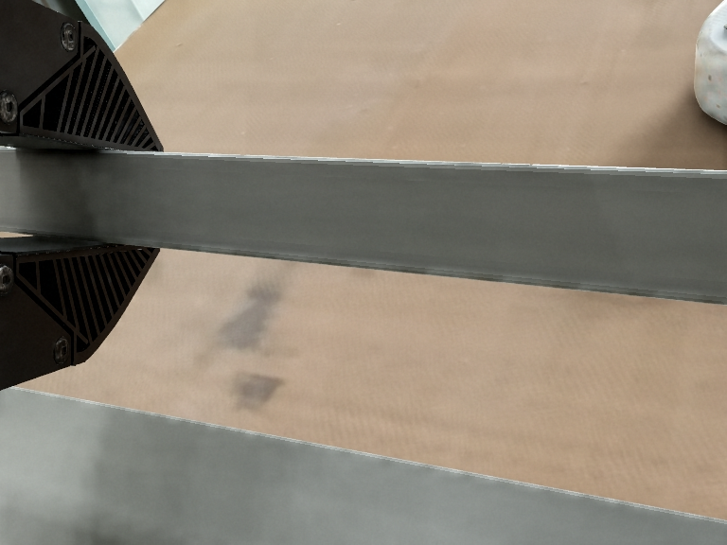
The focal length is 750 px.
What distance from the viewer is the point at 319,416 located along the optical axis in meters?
0.28

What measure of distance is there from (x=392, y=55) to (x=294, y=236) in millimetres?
337

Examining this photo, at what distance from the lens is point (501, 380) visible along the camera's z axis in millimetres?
275

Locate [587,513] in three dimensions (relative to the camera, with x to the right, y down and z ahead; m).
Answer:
(0.044, 0.048, 0.150)

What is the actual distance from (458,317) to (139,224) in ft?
0.55

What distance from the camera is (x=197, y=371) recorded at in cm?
31.8

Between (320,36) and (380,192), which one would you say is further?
(320,36)

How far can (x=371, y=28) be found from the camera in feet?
1.59

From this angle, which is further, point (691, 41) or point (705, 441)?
point (691, 41)

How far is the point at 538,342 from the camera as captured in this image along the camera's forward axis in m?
0.28

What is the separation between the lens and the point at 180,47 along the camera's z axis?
1.778 ft

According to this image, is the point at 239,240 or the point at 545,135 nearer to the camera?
the point at 239,240

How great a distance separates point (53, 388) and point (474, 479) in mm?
236

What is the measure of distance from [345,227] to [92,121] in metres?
0.06

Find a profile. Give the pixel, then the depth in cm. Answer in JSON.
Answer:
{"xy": [487, 217], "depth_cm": 12.8}

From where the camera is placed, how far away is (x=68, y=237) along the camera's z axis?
0.557 ft

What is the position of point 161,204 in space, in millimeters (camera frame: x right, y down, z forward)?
(-42, -14, 158)

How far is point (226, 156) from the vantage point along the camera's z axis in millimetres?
150
